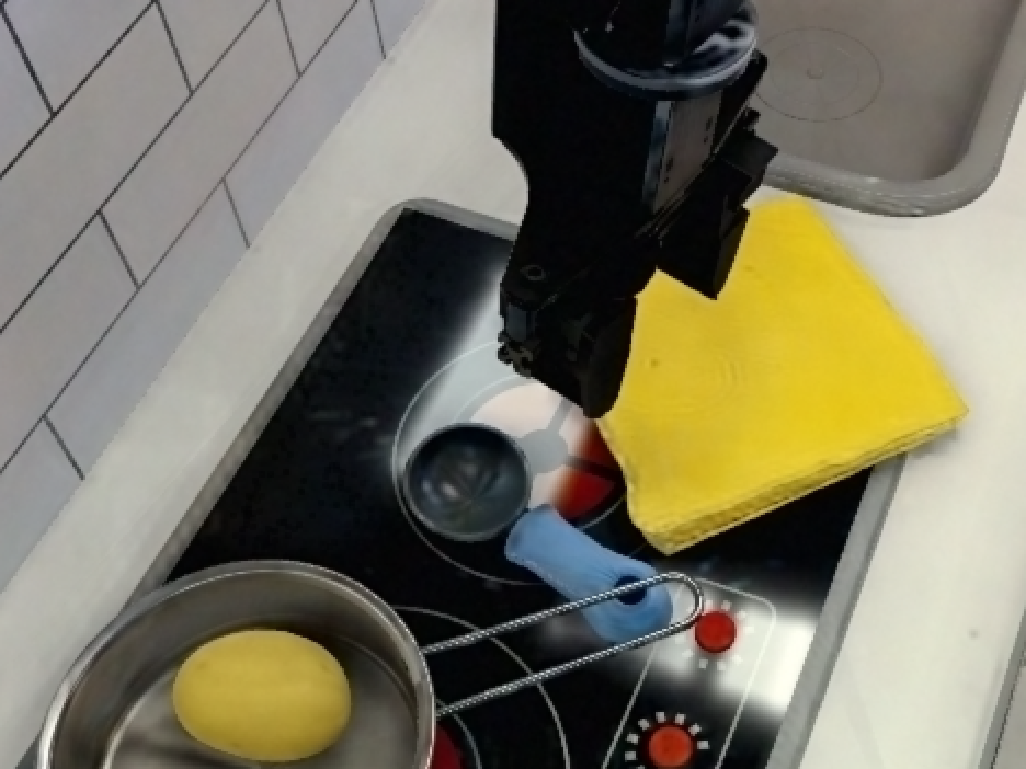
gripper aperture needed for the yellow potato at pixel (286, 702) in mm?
44 mm
